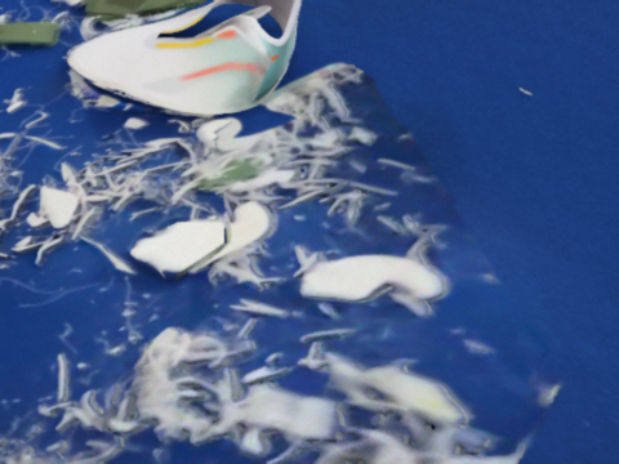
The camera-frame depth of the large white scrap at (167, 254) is 88.6 cm.
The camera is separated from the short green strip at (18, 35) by 115.0 cm.
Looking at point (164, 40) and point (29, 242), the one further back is point (164, 40).
